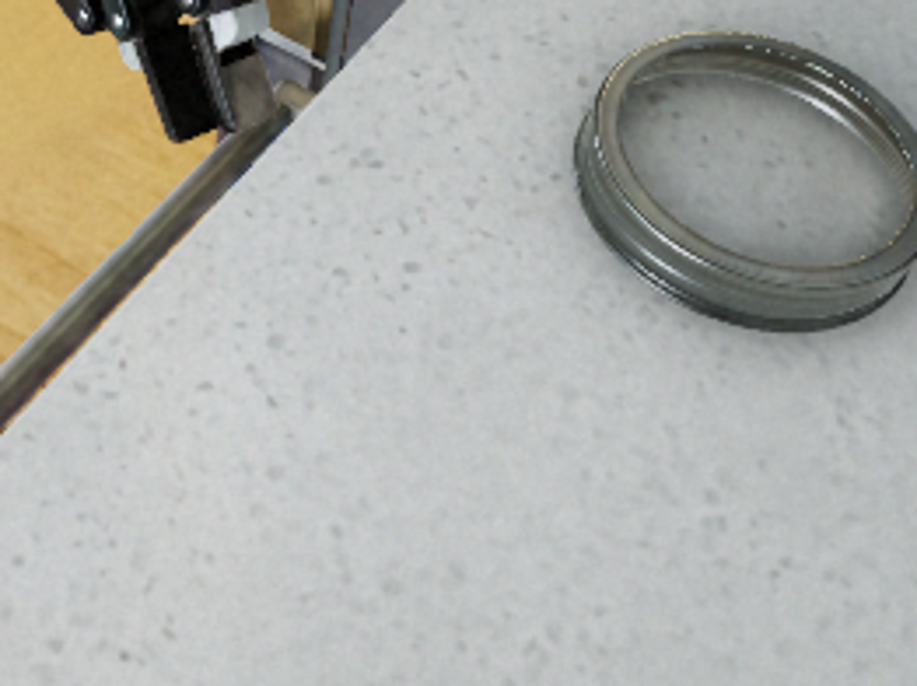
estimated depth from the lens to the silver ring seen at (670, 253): 289 millimeters
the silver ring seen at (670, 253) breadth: 82 millimeters
